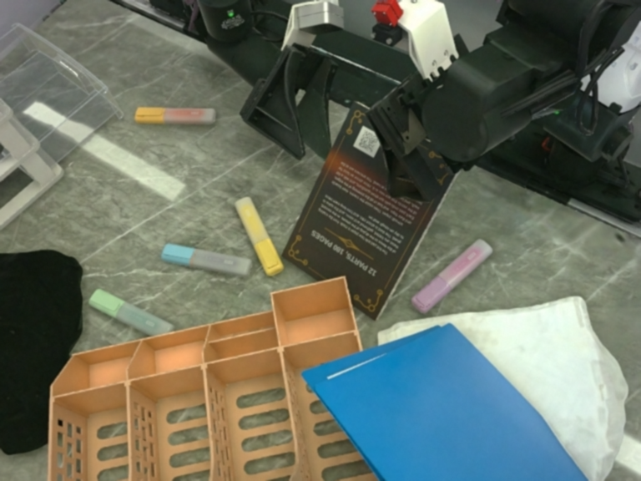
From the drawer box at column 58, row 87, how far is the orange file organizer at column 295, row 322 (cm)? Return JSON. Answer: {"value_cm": 54.4}
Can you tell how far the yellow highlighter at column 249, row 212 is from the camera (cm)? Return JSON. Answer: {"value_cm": 79.3}
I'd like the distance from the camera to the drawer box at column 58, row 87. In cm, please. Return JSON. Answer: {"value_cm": 94.2}
